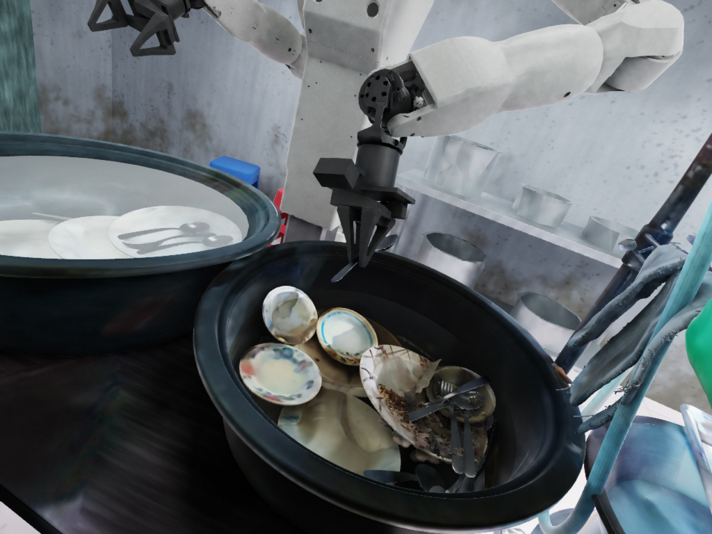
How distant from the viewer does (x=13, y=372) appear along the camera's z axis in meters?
0.459

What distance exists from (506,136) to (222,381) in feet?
6.893

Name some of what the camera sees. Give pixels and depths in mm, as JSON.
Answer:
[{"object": "grey cloth rag", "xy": [658, 265], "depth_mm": 368}, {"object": "oval plate", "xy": [276, 300], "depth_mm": 617}, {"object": "light blue hose", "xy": [616, 435], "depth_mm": 344}]

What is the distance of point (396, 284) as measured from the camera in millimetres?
740

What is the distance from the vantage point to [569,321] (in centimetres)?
205.4

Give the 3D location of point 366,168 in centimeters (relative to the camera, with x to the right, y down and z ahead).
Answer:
(1.3, -12.5, 46.3)

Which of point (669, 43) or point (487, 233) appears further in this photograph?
point (487, 233)

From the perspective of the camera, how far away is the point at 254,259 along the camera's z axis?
1.876ft

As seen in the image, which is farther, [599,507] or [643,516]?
[643,516]

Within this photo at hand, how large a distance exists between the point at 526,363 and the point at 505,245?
5.875ft

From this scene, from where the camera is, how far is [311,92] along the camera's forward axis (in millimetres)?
879

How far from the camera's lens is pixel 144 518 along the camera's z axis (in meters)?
0.365

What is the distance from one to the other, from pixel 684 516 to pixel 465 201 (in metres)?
1.428

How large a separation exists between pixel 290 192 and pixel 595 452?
837 millimetres

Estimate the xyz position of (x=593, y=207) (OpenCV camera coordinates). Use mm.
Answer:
(1288, -322, 1982)

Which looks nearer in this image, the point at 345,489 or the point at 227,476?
the point at 345,489

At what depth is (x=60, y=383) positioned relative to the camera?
0.464m

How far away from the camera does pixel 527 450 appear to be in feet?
1.507
